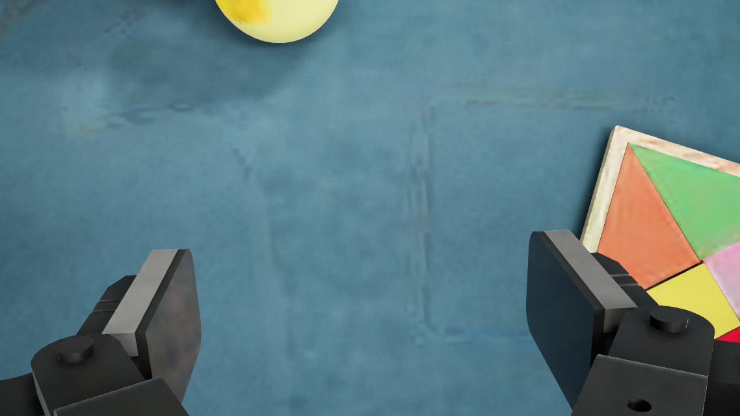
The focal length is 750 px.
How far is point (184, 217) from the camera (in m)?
0.397
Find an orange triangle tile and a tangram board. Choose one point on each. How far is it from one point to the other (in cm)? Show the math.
Orange triangle tile: pixel (637, 210), depth ≈ 38.6 cm
Tangram board: pixel (607, 190), depth ≈ 38.9 cm
Gap in the image plane ≈ 1.8 cm
Depth gap = 38.9 − 38.6 = 0.3 cm
Distance = √(gap in the image plane² + depth gap²) = √(1.8² + 0.3²) = 1.8 cm
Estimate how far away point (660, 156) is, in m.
0.393
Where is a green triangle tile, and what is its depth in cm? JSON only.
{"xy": [714, 213], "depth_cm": 38.5}
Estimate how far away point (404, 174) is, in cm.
40.2
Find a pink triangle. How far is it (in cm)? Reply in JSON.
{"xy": [730, 273], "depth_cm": 37.8}
